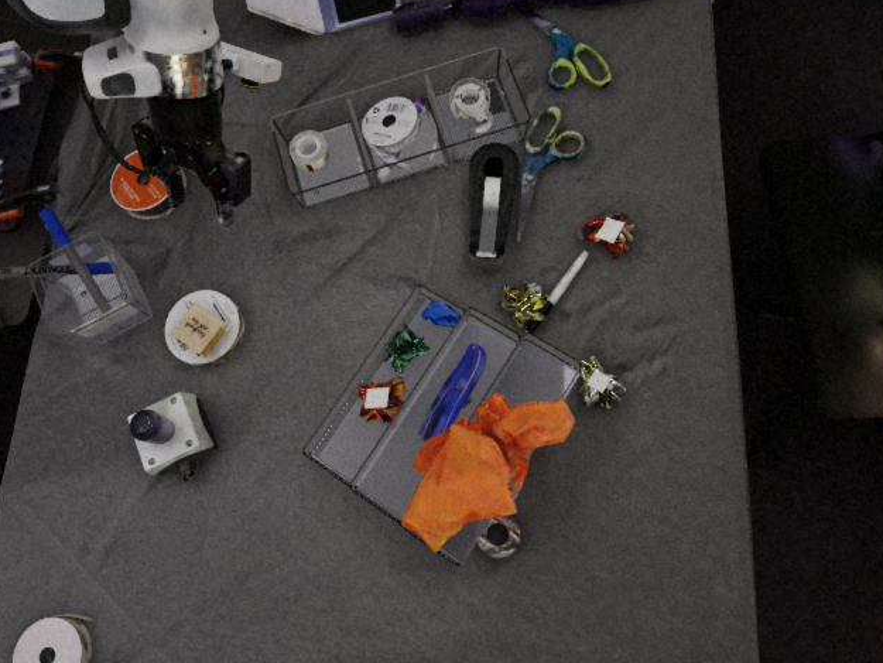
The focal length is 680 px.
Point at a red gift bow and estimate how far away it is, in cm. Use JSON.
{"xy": [615, 225], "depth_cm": 86.1}
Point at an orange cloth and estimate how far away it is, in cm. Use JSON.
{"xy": [476, 465], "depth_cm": 69.3}
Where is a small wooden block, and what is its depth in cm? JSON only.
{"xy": [201, 338], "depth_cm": 85.1}
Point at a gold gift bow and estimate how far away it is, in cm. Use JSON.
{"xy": [517, 303], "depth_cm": 84.9}
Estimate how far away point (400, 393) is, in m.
0.804
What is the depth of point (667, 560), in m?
0.768
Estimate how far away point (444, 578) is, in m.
0.783
